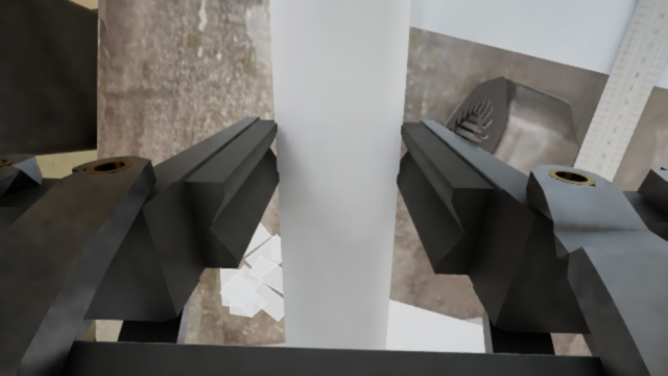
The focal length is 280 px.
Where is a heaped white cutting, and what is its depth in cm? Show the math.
Position in the image: (239, 285)
Opposite edges: (228, 281), (259, 310)
Apparent size = √((259 - 228)² + (310 - 281)²) = 42 px
Physical size ≈ 4.2 cm
Distance from the camera = focal length · physical size / apparent size = 280 · 4.2 / 42 = 28.0 cm
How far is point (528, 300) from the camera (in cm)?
4.7
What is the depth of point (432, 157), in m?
0.068
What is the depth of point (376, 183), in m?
0.105
